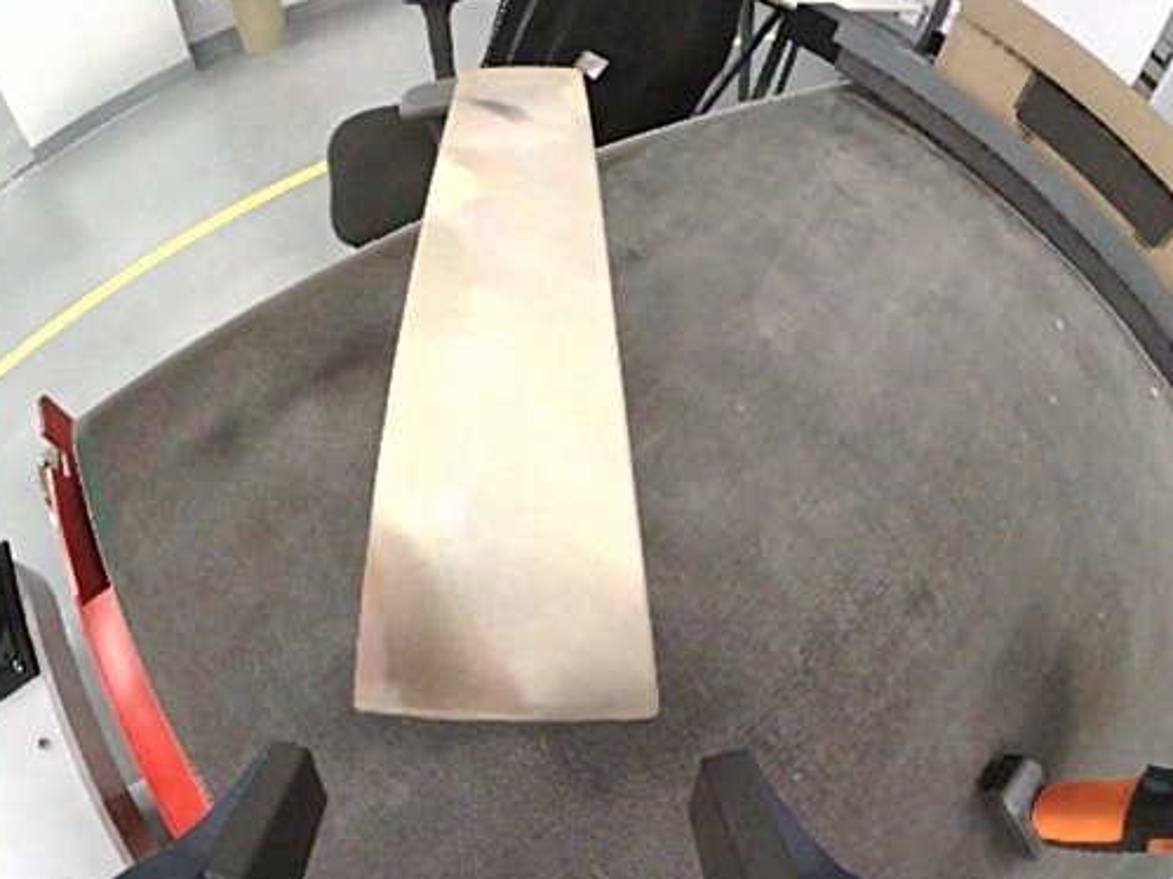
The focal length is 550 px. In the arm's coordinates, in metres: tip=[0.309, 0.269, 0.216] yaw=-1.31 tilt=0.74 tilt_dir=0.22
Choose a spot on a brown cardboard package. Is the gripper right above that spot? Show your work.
Brown cardboard package: pixel (454, 593)
Spot straight below the gripper: (508, 745)
Gap right in the image ≈ -0.009 m
Gap up in the image ≈ 0.042 m
Image right, in the arm's axes = (cos(yaw), sin(yaw)) = (cos(-1.31), sin(-1.31)) = (0.258, -0.966)
Image up, in the arm's axes = (-sin(yaw), cos(yaw)) = (0.966, 0.258)
Move = gap right * image right + gap up * image up = -0.009 * (0.258, -0.966) + 0.042 * (0.966, 0.258) = (0.038, 0.020) m
Target = tip + move = (0.309, 0.269) + (0.038, 0.020) = (0.347, 0.289) m
Length of the move = sqrt(0.038^2 + 0.020^2) = 0.043 m
Lined up (within 0.02 m)? 0.043 >= 0.02, so no
